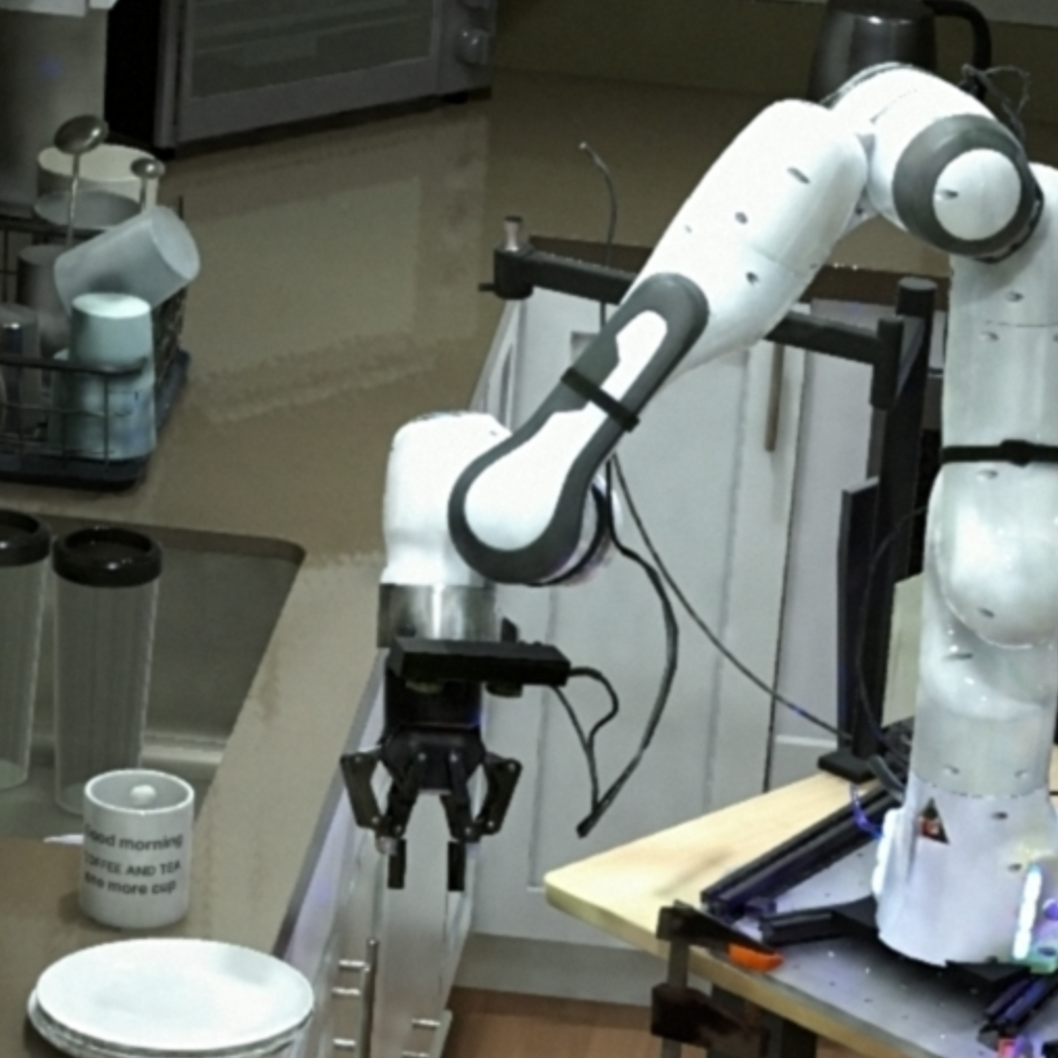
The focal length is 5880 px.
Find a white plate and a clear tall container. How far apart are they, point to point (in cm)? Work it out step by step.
White plate: pixel (192, 1011), depth ≈ 423.5 cm
Clear tall container: pixel (92, 642), depth ≈ 509.6 cm
Offset in the image plane ≈ 33.0 cm
Depth offset = 509.6 - 423.5 = 86.1 cm
Total distance = √(offset in the image plane² + depth offset²) = √(33.0² + 86.1²) = 92.2 cm
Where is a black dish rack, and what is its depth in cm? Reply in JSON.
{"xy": [82, 394], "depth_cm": 526.7}
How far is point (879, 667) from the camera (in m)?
5.020
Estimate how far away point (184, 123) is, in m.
6.214
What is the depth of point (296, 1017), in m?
4.217
